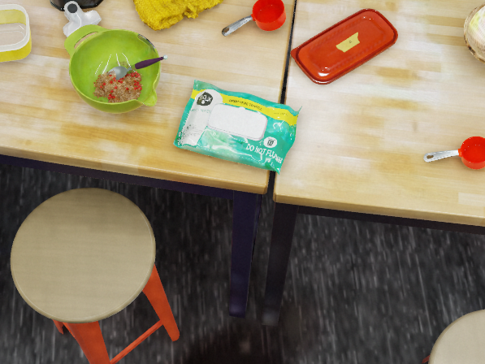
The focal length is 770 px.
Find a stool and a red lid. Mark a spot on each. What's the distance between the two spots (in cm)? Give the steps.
Stool: pixel (66, 254), depth ~ 181.0 cm
Red lid: pixel (357, 35), depth ~ 172.9 cm
Difference in the image plane ~ 83.4 cm
Depth difference = 181.0 - 172.9 = 8.1 cm
Total distance = sqrt(difference in the image plane**2 + depth difference**2) = sqrt(83.4**2 + 8.1**2) = 83.8 cm
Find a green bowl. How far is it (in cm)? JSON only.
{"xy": [116, 44], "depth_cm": 166.1}
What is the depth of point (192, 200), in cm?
262.1
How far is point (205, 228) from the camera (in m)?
2.572
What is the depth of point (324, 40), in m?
1.724
